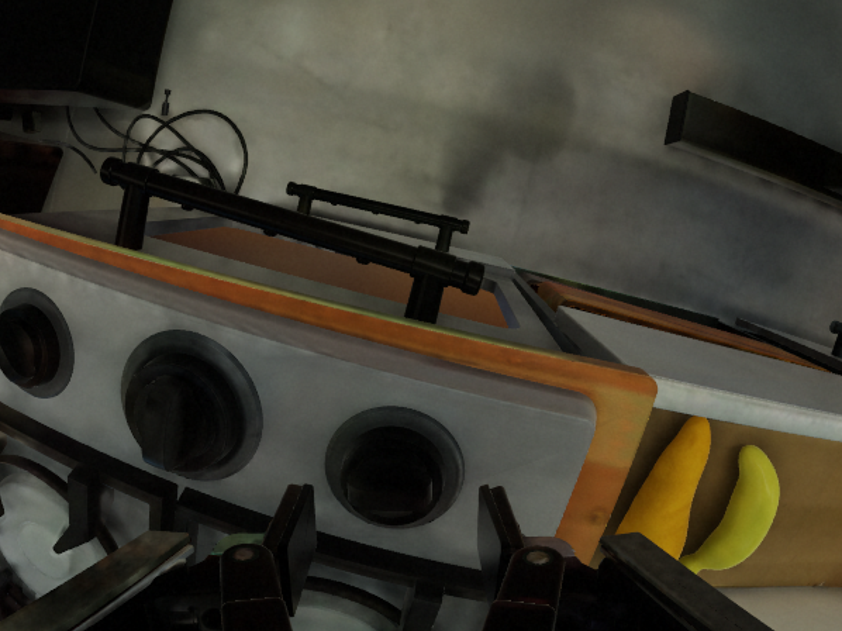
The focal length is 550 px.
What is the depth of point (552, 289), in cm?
49.9
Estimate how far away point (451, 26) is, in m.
0.731
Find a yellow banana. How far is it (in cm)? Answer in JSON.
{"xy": [756, 488], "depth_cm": 24.9}
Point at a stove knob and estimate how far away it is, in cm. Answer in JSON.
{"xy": [407, 466], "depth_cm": 17.3}
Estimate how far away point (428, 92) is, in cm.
74.3
